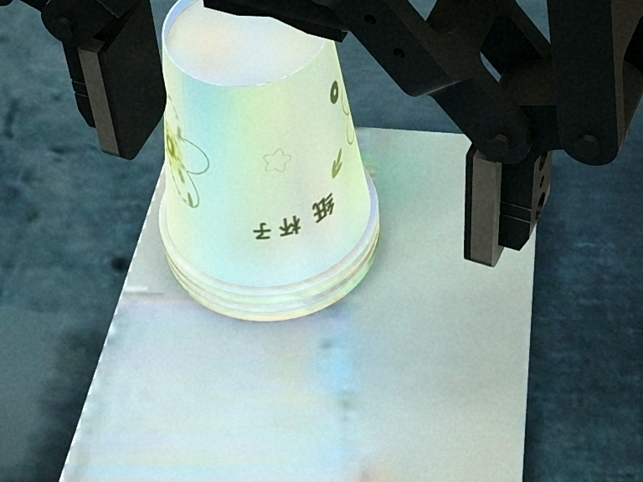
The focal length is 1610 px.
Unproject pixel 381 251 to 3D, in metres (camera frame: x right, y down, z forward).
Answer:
(0.022, 0.004, 0.582)

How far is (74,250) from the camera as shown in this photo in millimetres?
620

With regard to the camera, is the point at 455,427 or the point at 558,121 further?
the point at 455,427

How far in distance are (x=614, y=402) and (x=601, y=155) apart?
0.262 metres

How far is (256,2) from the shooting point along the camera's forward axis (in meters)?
0.323

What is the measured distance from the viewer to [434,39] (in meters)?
0.307

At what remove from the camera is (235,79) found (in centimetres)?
50.3

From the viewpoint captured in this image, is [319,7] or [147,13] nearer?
[319,7]

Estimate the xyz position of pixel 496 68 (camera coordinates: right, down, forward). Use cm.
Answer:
(3.7, -3.6, 33.6)

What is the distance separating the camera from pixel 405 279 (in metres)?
0.573

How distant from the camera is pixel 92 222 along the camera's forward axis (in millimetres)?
629

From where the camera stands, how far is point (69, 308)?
1.974 ft

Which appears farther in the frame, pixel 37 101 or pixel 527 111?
pixel 37 101

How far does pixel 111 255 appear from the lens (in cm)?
61.7

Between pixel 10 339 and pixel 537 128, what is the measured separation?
1.048 feet

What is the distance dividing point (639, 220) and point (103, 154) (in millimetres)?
215

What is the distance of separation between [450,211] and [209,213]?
0.102 m
